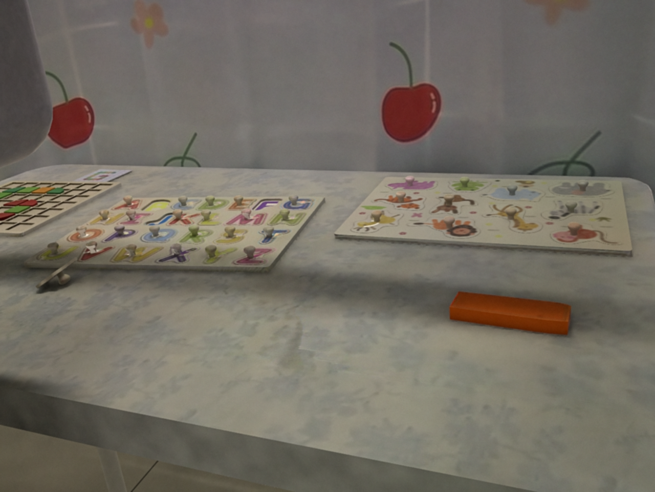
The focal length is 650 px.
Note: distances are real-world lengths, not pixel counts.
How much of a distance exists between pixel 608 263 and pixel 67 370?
48.9 cm

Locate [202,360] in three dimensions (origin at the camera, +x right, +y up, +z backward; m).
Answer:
(-0.099, -0.091, -0.521)

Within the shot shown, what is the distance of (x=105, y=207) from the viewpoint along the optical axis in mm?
932

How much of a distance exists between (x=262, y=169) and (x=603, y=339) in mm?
664

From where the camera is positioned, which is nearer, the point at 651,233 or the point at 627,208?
the point at 651,233

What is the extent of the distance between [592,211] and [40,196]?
0.784 m

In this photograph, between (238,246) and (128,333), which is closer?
(128,333)

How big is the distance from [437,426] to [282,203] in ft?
1.593

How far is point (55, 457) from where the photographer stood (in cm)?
159.2

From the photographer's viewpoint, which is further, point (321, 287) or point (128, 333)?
point (321, 287)

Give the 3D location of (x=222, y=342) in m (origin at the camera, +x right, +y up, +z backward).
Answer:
(-0.087, -0.080, -0.545)

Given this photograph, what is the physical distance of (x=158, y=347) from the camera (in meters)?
0.547

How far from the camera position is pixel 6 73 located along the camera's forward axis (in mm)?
400

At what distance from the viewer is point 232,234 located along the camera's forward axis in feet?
2.473

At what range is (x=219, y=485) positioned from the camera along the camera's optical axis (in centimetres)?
145.0

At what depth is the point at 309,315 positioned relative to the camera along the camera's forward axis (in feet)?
1.883

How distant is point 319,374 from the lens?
0.488m
